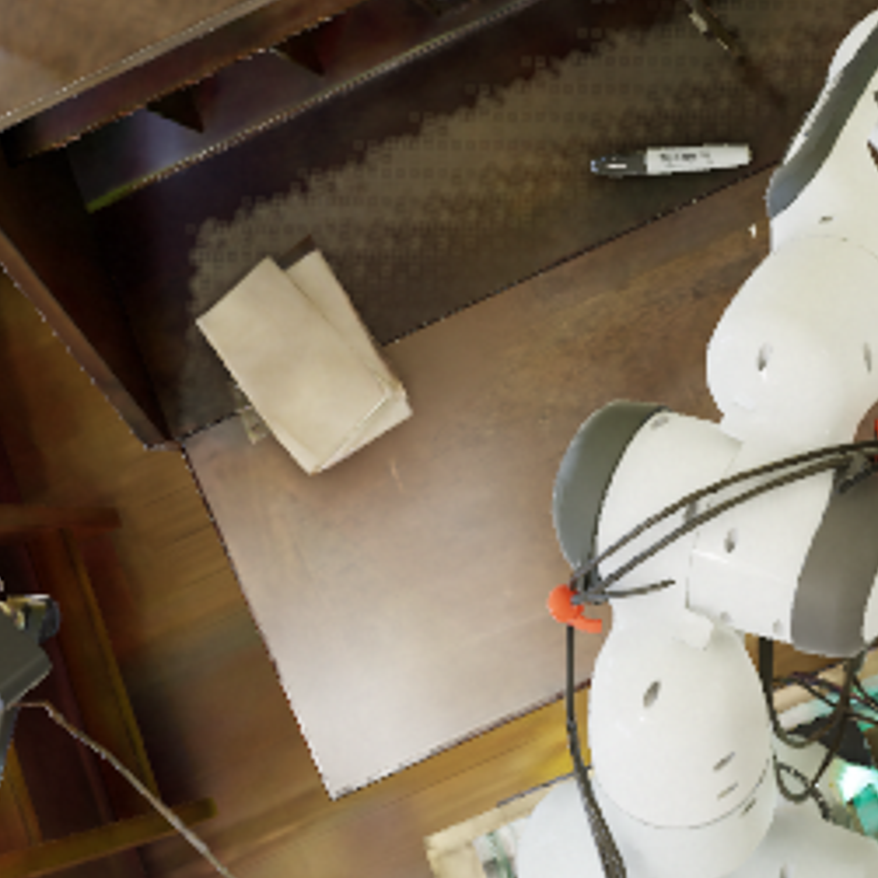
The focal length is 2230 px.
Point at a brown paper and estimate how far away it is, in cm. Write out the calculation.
Position in the image: (341, 369)
Edge pixels: (249, 272), (362, 447)
Apparent size = √((362 − 249)² + (447 − 272)²) = 208 px
True size ≈ 18.4 cm
Depth = focal length × true size ÷ apparent size = 2230 × 18.4 ÷ 208 = 197.3 cm
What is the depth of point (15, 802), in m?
2.292
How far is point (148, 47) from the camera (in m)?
1.727
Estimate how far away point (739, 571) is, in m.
1.256
